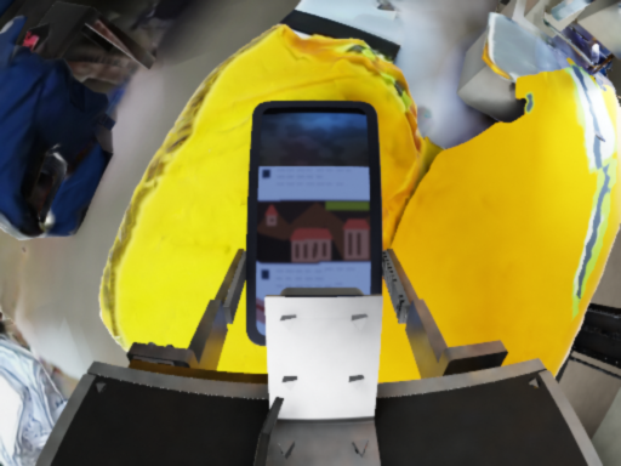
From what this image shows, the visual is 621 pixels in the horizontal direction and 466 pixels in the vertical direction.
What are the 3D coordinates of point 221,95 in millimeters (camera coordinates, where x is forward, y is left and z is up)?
(318, 101, 157)

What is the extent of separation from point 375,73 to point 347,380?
294 millimetres

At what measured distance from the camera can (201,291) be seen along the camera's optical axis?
28.9 cm

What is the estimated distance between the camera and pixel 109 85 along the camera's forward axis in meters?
1.072

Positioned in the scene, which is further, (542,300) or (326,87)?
(542,300)

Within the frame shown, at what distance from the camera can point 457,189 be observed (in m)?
0.296

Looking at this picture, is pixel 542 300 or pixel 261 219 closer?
pixel 261 219

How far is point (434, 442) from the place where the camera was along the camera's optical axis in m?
0.063

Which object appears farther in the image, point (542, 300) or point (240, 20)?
point (240, 20)

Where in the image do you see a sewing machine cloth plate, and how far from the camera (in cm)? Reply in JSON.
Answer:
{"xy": [527, 51], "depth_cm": 25.1}

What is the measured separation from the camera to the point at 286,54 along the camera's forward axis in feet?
1.023

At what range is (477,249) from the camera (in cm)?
30.4

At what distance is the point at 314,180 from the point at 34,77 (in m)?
1.008

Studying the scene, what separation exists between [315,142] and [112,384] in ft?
0.534

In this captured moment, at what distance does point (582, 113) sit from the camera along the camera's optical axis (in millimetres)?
242

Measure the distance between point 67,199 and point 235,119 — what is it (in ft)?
3.363

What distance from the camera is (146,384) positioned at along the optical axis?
0.079 metres

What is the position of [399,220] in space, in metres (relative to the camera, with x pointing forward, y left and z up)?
(0.319, -0.095, 0.014)
